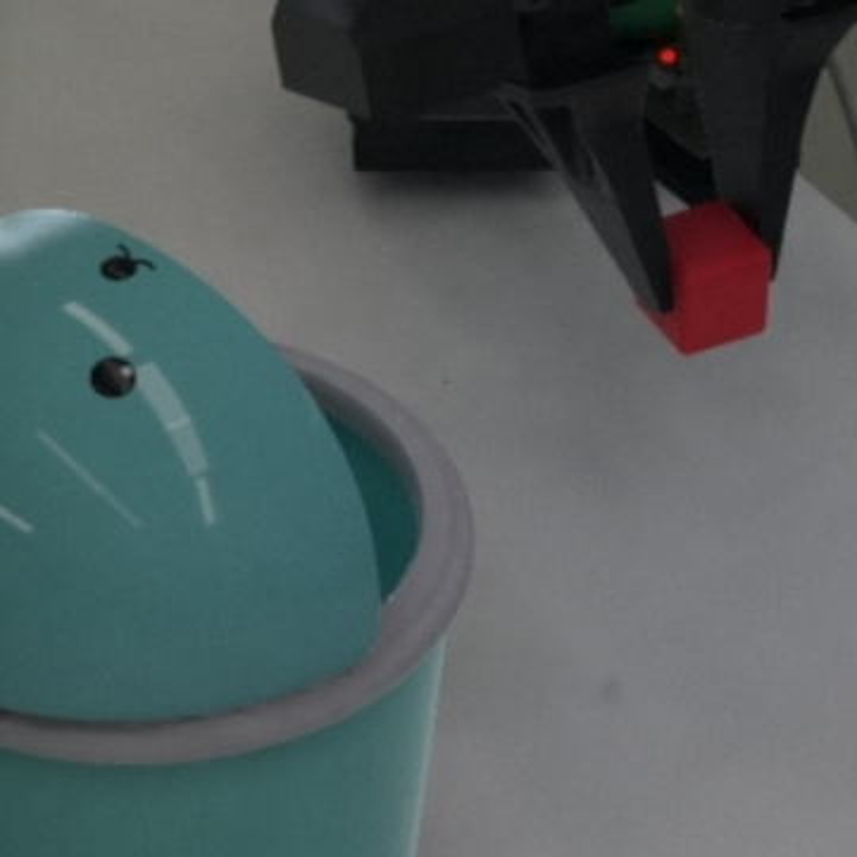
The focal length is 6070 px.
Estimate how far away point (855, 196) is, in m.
2.94
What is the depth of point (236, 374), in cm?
127.6
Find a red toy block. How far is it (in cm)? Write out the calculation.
Location: (729, 251)
Endpoints: (682, 209), (723, 344)
Apparent size = sqrt((723 - 682)^2 + (344 - 209)^2) = 141 px
Physical size ≈ 3.5 cm
Distance from the camera = focal length * physical size / apparent size = 6070 * 3.5 / 141 = 150.7 cm
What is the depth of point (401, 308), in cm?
160.6
